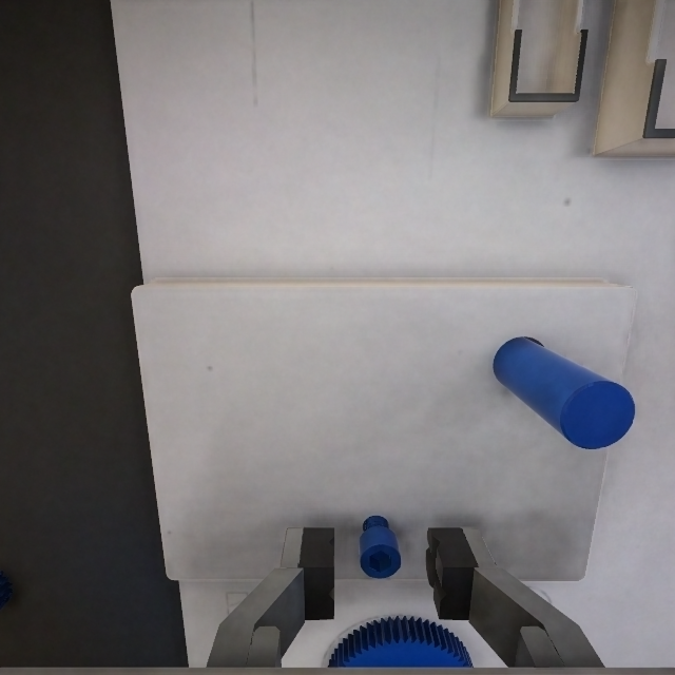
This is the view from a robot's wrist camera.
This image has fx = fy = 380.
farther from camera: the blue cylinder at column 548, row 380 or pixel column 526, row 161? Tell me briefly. pixel column 526, row 161
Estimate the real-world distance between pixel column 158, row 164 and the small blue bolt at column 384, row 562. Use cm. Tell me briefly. Straight line: 14.3 cm.
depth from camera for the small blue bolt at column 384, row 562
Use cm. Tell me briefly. 12.1 cm, roughly.
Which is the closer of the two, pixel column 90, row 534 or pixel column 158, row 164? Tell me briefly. Pixel column 158, row 164, by the look of it.
